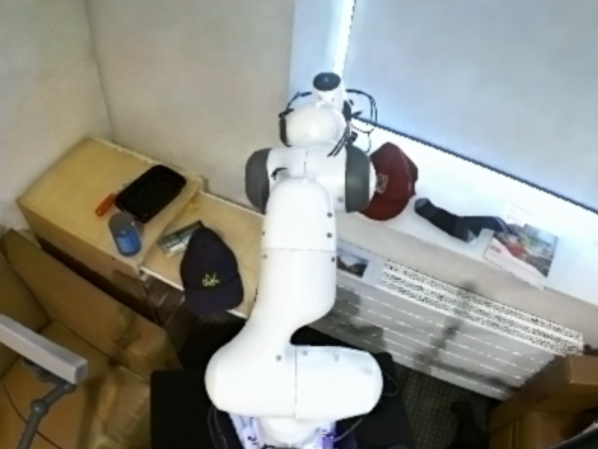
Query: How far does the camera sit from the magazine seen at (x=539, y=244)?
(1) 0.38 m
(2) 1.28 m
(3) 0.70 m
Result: 2
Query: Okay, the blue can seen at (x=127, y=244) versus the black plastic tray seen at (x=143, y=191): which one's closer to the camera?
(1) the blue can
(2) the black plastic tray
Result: 1
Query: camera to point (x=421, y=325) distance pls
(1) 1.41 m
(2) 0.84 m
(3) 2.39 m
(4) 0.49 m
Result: 1
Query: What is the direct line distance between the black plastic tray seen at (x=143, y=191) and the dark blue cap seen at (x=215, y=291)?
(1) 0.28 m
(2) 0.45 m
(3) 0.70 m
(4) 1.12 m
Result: 2
